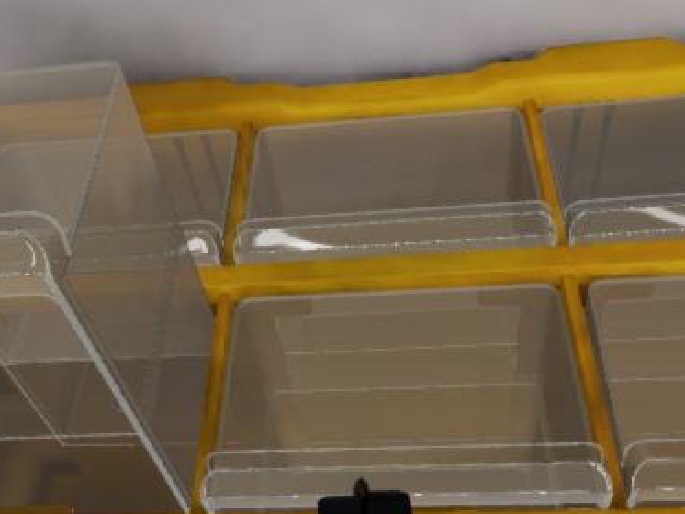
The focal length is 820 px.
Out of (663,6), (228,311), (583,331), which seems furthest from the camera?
(663,6)

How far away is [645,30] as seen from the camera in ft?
1.144

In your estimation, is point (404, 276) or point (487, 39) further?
point (487, 39)

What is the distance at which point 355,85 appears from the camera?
14.01 inches

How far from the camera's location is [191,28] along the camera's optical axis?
1.139 feet

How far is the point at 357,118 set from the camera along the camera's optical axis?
1.161 feet

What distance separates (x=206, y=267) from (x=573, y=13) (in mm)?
184

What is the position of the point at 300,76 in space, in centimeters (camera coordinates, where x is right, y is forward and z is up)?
(-1.9, 36.6, 8.1)

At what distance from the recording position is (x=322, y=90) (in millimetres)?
356

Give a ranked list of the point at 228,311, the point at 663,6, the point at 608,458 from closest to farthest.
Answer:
the point at 608,458 → the point at 228,311 → the point at 663,6

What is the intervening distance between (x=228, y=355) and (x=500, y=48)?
17.9 cm

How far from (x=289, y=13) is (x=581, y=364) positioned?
186 millimetres

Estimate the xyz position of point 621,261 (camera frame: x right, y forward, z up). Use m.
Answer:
(0.094, 0.282, -0.002)

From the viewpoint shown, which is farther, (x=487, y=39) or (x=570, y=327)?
(x=487, y=39)

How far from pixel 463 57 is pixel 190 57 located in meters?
0.120

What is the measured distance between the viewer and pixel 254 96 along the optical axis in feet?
1.153

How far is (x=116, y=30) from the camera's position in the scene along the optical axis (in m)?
0.348

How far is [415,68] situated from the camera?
363 mm

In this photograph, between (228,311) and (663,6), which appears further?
(663,6)

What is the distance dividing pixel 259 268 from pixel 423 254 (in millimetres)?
59

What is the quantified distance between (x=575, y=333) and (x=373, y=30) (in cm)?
15.8

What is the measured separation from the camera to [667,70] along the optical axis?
336mm

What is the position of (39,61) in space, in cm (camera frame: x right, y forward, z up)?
(-13.6, 36.0, 8.8)
